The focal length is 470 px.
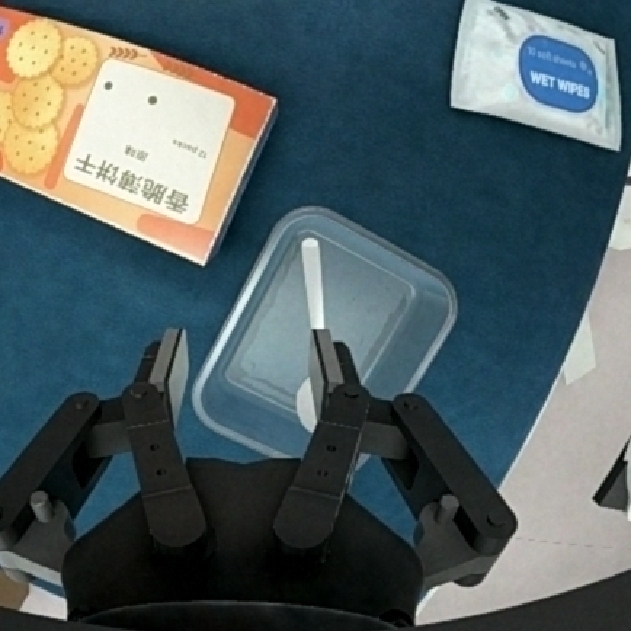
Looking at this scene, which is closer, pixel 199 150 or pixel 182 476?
pixel 182 476

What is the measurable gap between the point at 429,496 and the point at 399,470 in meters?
0.02

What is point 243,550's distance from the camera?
95mm

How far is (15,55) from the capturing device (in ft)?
0.63

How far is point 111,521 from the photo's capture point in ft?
0.32

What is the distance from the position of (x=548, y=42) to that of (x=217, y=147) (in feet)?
0.74

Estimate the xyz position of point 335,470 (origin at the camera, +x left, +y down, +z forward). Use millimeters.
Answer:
(-5, 38, 111)

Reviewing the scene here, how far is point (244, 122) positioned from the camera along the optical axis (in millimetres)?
217

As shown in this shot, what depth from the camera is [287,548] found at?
0.292ft

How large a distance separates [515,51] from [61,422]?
1.011 feet

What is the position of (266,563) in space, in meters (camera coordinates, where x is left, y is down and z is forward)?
(0.009, 0.054, 0.092)

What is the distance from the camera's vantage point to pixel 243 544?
9.6 cm

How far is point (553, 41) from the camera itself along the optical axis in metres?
0.24

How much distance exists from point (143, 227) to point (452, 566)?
0.674ft

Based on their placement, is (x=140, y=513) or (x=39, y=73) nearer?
(x=140, y=513)

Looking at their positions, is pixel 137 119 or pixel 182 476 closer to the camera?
pixel 182 476

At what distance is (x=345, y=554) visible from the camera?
0.10 m

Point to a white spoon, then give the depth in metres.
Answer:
[313,278], 0.283 metres
